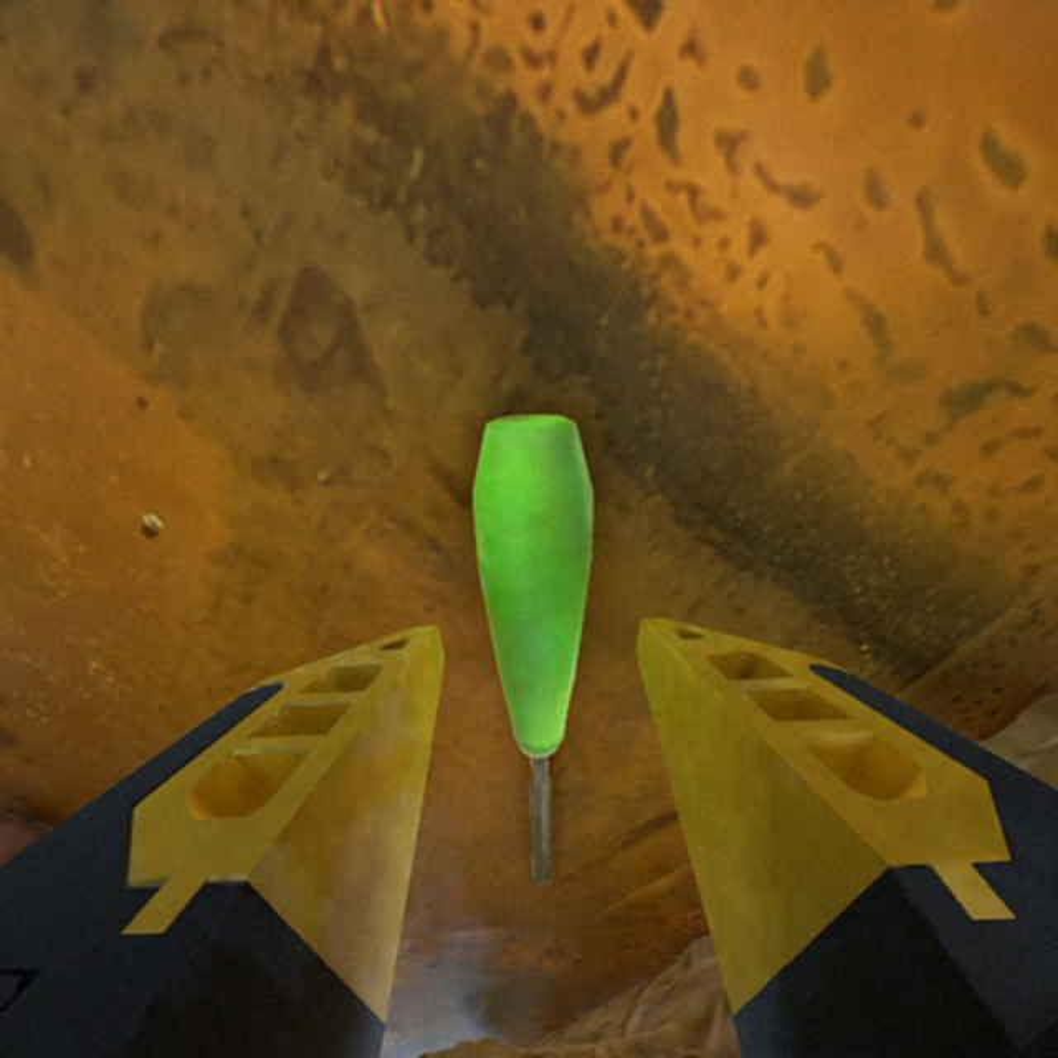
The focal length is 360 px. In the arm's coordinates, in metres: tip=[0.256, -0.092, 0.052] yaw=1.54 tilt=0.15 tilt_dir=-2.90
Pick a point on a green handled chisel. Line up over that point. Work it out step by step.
Green handled chisel: at (523, 579)
Going straight down, the gripper lands at: (538, 622)
Error right in the picture: about -0.003 m
Error up in the picture: about 0.015 m
Picture right, in the arm's axes = (cos(yaw), sin(yaw)) = (cos(1.54), sin(1.54)) = (0.031, 1.000)
Picture up, in the arm's axes = (-sin(yaw), cos(yaw)) = (-1.000, 0.031)
Move = error right * picture right + error up * picture up = -0.003 * (0.031, 1.000) + 0.015 * (-1.000, 0.031) = (-0.015, -0.003) m
Goal = tip + move = (0.256, -0.092) + (-0.015, -0.003) = (0.241, -0.095) m
Length of the move = sqrt((-0.015)^2 + (-0.003)^2) = 0.015 m
Lined up to begin with (within 0.02 m)? 0.015 < 0.02, so yes
